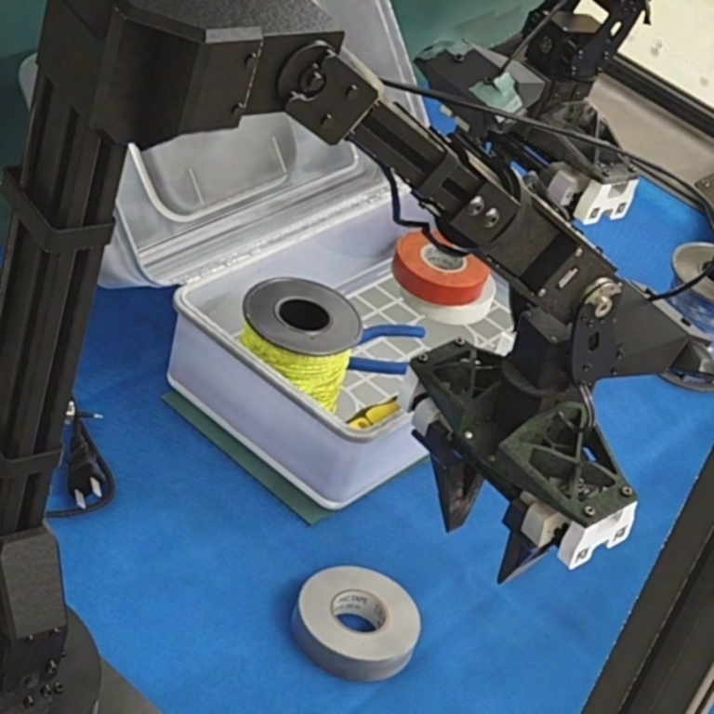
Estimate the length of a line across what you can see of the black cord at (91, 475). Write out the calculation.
Physical size ≈ 3.1 cm
Edge pixels: (68, 469), (115, 483)
Apparent size = √((115 − 68)² + (483 − 469)²) = 49 px
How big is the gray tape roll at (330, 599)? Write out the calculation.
Physical size ≈ 7.4 cm
Edge pixels: (296, 604), (415, 643)
Apparent size = √((415 − 296)² + (643 − 604)²) = 125 px
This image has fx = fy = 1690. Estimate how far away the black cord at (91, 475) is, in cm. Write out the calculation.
Distance from the camera = focal length × physical size ÷ apparent size = 1690 × 3.1 ÷ 49 = 106.9 cm
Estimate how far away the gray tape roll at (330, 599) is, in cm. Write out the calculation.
Distance from the camera = focal length × physical size ÷ apparent size = 1690 × 7.4 ÷ 125 = 100.0 cm
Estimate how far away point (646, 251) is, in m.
1.44
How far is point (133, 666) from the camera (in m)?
0.95
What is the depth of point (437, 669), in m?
1.01
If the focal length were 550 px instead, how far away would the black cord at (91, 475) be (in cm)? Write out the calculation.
Distance from the camera = focal length × physical size ÷ apparent size = 550 × 3.1 ÷ 49 = 34.8 cm
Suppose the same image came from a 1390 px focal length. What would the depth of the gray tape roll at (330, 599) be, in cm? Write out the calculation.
Distance from the camera = focal length × physical size ÷ apparent size = 1390 × 7.4 ÷ 125 = 82.3 cm
